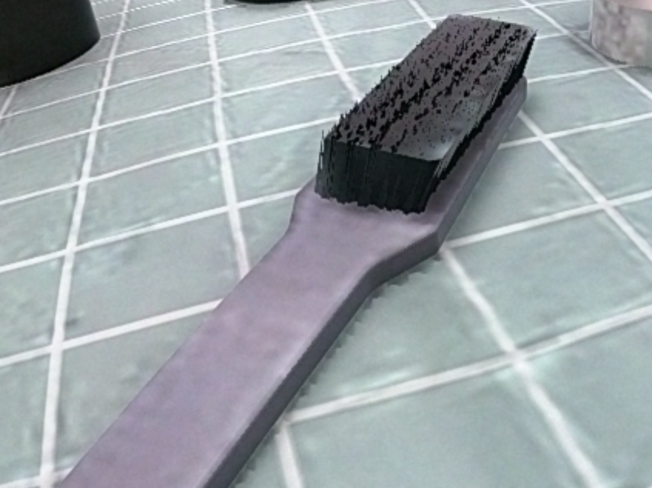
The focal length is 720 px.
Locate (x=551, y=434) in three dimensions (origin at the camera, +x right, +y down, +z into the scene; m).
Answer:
(0.038, 0.034, 0.118)

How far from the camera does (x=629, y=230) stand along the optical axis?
0.159 meters

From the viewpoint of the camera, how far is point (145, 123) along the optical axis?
24.8 cm

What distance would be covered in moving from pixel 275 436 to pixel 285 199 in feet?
0.262

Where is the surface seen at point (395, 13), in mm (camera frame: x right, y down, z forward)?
(29, -103, 307)

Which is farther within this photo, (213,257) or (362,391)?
(213,257)

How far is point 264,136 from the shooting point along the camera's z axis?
22.5cm

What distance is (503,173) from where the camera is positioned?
0.188 m

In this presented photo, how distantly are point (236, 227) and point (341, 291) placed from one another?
0.050 m

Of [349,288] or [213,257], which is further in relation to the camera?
[213,257]

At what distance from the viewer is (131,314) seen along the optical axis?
16.4 cm

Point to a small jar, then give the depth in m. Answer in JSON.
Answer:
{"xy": [606, 34], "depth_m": 0.237}

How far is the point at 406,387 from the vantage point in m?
0.133

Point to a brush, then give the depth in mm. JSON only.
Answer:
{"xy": [141, 474], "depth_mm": 116}

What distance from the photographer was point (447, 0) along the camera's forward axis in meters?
0.314

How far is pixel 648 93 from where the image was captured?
216 mm

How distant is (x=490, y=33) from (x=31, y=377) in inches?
6.41
